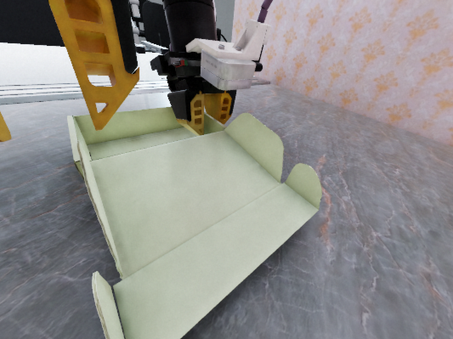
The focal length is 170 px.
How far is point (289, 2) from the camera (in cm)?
57.8
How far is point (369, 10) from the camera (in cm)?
45.1
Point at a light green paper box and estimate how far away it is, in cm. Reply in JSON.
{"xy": [181, 197], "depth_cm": 13.1}
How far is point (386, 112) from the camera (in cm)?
49.9
